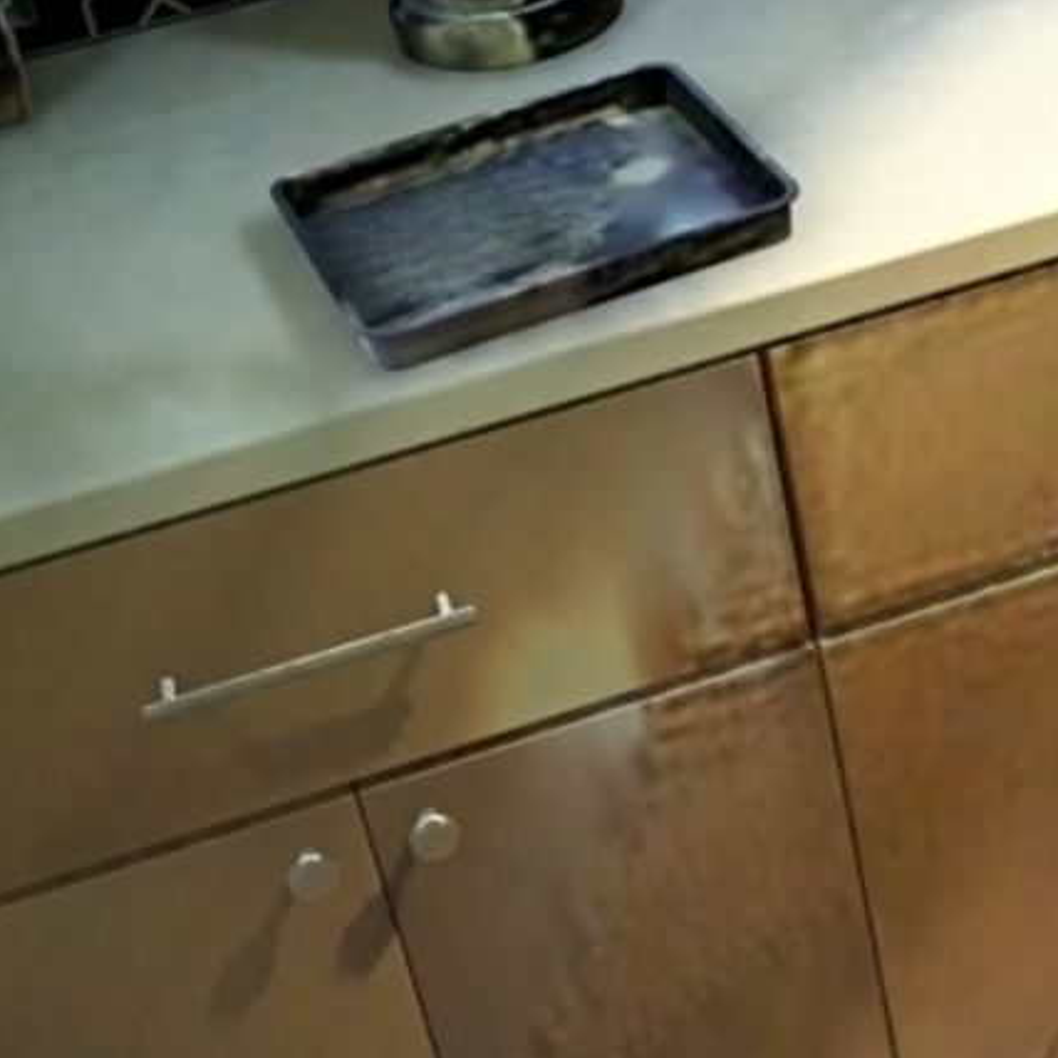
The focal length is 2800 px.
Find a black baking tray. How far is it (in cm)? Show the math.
Position in the image: (699, 187)
Endpoints: (322, 280), (750, 137)
Apparent size = √((750 - 322)² + (280 - 137)²) = 451 px
Real size ≈ 28.0 cm
Depth = focal length · real size / apparent size = 2800 · 28.0 / 451 = 173.8 cm
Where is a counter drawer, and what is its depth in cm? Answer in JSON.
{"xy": [950, 452], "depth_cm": 175.3}
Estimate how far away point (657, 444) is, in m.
1.677
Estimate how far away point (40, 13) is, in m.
2.082
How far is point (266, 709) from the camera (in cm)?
166.7
